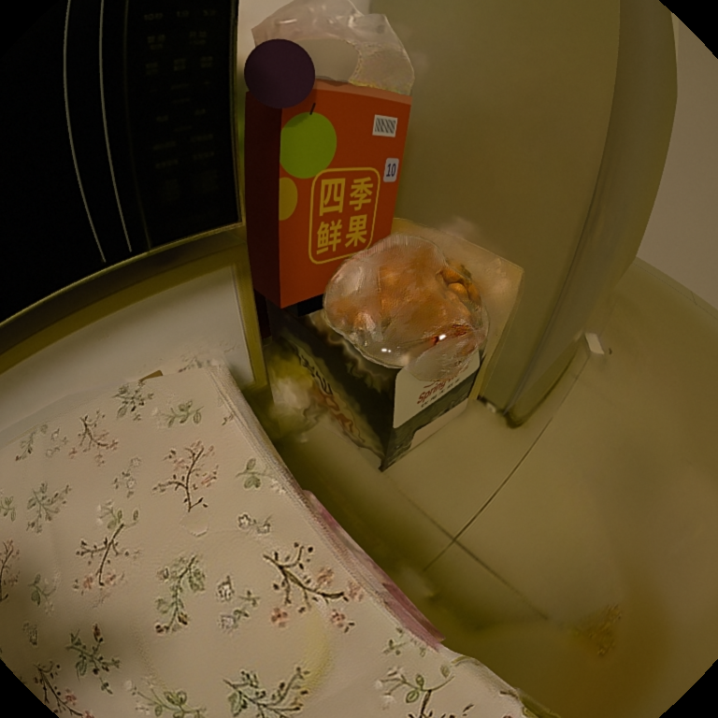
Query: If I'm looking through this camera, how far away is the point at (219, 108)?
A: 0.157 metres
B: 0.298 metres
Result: A
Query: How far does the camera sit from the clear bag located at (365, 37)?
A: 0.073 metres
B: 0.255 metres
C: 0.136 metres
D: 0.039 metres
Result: B
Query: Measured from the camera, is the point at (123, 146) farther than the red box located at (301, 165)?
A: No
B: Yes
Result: A
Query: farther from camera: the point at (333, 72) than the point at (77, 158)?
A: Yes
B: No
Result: A
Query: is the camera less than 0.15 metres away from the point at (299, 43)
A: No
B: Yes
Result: A
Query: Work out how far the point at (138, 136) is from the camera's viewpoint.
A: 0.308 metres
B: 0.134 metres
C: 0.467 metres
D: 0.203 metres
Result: B
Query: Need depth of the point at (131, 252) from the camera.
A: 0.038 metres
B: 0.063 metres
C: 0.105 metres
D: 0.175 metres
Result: D
